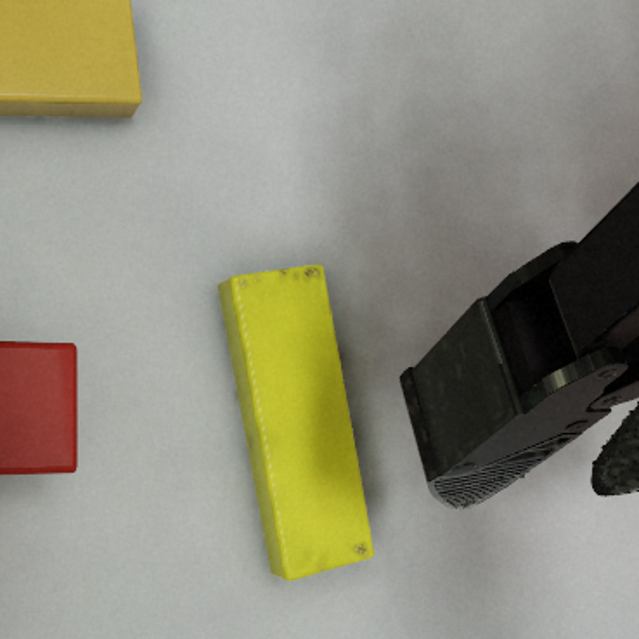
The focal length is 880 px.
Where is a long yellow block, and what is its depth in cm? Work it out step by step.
Position in the image: (286, 307)
Edges: (269, 270), (323, 571)
Span in pixels = √((323 − 269)² + (571 − 270)²) = 306 px
Actual span ≈ 9.1 cm
Distance from the camera = focal length × actual span / span in pixels = 880 × 9.1 / 306 = 26.2 cm
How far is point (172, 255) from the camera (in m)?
0.26
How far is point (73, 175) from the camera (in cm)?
25.3
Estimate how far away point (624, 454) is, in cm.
25.7
